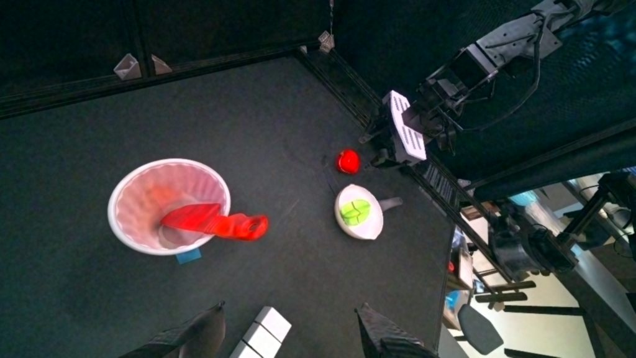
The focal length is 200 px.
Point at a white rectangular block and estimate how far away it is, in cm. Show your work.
Location: (278, 326)
Edges: (260, 311), (286, 334)
Apparent size = sqrt((286 - 260)^2 + (334 - 311)^2) = 35 px
Physical size ≈ 4.9 cm
Depth = focal length * physical size / apparent size = 200 * 4.9 / 35 = 28.0 cm
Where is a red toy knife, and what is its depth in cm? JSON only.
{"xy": [238, 224], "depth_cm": 18.7}
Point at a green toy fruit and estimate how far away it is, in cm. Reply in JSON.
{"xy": [357, 206], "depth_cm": 42.0}
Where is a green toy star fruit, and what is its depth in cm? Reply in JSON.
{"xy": [349, 217], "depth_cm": 40.3}
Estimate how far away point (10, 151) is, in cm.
24.0
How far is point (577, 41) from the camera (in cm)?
46.9
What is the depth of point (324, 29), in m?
0.70
